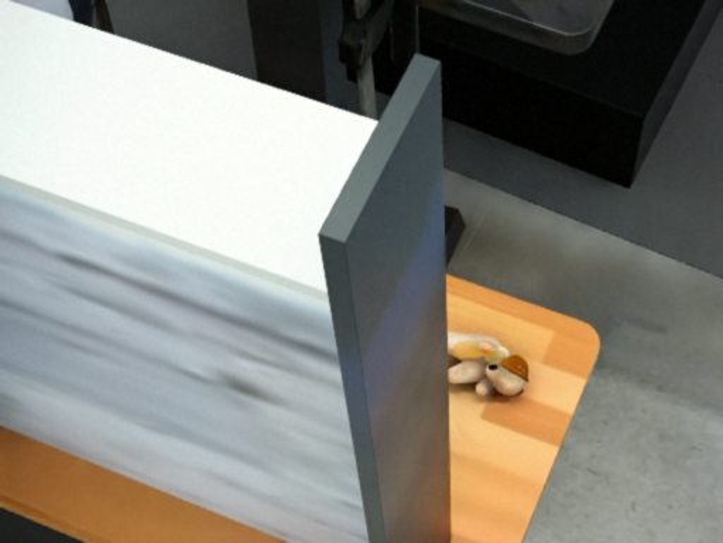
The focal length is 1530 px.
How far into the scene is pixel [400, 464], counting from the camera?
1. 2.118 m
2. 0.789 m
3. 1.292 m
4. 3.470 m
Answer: 2
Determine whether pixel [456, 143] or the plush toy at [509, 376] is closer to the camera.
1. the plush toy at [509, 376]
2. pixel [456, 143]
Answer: 1
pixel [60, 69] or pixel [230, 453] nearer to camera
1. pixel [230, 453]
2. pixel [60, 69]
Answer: 2
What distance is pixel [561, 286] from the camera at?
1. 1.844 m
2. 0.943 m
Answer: 1
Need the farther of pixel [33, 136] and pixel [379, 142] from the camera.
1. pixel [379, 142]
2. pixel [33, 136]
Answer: 2
